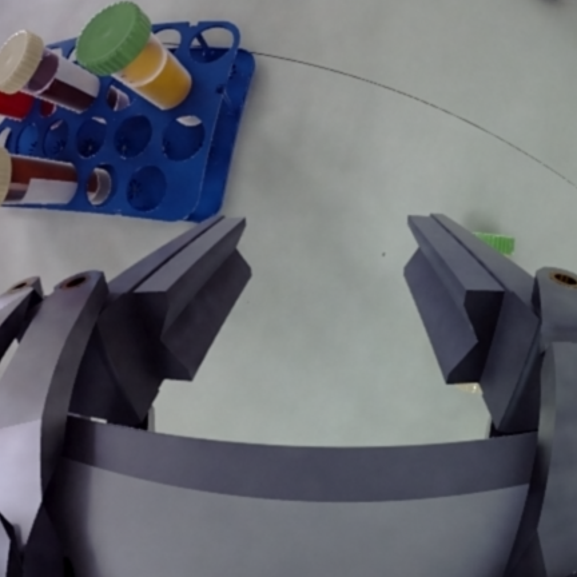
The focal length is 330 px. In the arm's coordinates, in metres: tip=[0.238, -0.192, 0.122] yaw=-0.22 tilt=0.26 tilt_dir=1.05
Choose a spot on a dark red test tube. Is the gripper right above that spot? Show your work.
Dark red test tube: at (62, 180)
Spot straight below the gripper: (321, 233)
Error right in the image ≈ -0.160 m
Error up in the image ≈ 0.047 m
Image right, in the arm's axes = (cos(yaw), sin(yaw)) = (cos(-0.22), sin(-0.22)) = (0.976, -0.218)
Image up, in the arm's axes = (-sin(yaw), cos(yaw)) = (0.218, 0.976)
Move = error right × image right + error up × image up = -0.160 × (0.976, -0.218) + 0.047 × (0.218, 0.976) = (-0.146, 0.081) m
Goal = tip + move = (0.238, -0.192) + (-0.146, 0.081) = (0.092, -0.111) m
Length of the move = √((-0.146)² + 0.081²) = 0.167 m
Lined up (within 0.02 m)? 0.167 ≥ 0.02, so no
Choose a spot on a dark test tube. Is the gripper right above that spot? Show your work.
Dark test tube: at (47, 83)
Spot straight below the gripper: (321, 233)
Error right in the image ≈ -0.152 m
Error up in the image ≈ 0.101 m
Image right, in the arm's axes = (cos(yaw), sin(yaw)) = (cos(-0.22), sin(-0.22)) = (0.976, -0.218)
Image up, in the arm's axes = (-sin(yaw), cos(yaw)) = (0.218, 0.976)
Move = error right × image right + error up × image up = -0.152 × (0.976, -0.218) + 0.101 × (0.218, 0.976) = (-0.126, 0.132) m
Goal = tip + move = (0.238, -0.192) + (-0.126, 0.132) = (0.112, -0.060) m
Length of the move = √((-0.126)² + 0.132²) = 0.182 m
Lined up (within 0.02 m)? 0.182 ≥ 0.02, so no
